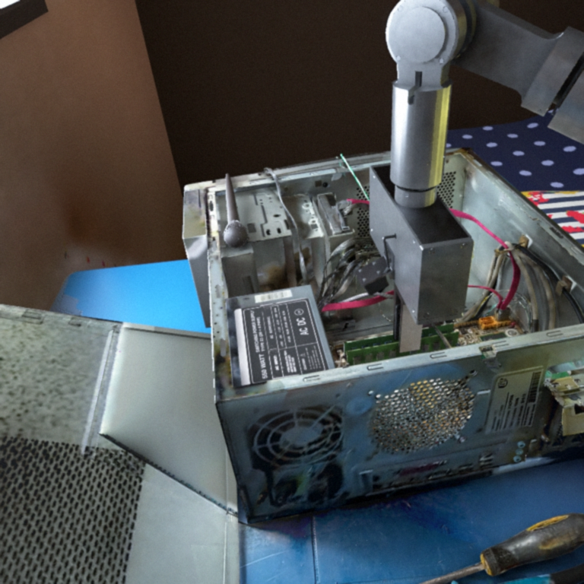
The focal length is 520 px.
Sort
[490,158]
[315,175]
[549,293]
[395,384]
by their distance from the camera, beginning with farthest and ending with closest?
1. [490,158]
2. [315,175]
3. [549,293]
4. [395,384]

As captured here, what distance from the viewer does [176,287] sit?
0.808 m

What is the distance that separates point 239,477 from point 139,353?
0.231 metres

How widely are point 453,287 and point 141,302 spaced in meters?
0.499

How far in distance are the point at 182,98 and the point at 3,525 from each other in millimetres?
1822

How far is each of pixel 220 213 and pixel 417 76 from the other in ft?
1.022

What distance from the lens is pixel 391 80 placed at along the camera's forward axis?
6.772 feet

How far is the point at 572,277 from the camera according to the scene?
52.8 centimetres

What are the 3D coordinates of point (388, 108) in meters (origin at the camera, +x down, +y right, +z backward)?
(-0.748, 0.395, -2.128)

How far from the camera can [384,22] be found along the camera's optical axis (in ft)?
6.344

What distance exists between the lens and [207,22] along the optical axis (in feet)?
6.057

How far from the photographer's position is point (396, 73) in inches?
80.70

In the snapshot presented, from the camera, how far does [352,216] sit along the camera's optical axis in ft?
2.433

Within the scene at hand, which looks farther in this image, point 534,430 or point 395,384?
point 534,430

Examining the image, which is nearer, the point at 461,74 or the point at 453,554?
the point at 453,554

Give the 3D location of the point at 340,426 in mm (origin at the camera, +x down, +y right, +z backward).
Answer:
(109, 39, -426)

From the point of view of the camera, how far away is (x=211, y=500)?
19.56 inches

